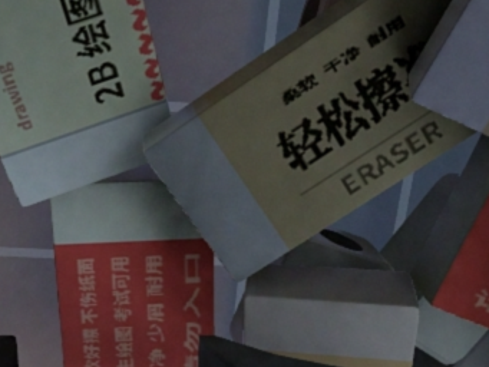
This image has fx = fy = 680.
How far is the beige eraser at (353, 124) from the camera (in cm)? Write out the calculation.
True size ≈ 2.7 cm
Opposite edges: (291, 34), (394, 184)
Size in the image = √((394 - 291)² + (184 - 34)²) = 182 px
Depth = focal length · true size / size in the image = 680 · 2.7 / 182 = 10.1 cm
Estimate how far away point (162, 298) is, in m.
0.12
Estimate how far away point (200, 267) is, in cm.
11.7
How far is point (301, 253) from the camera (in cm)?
11.5
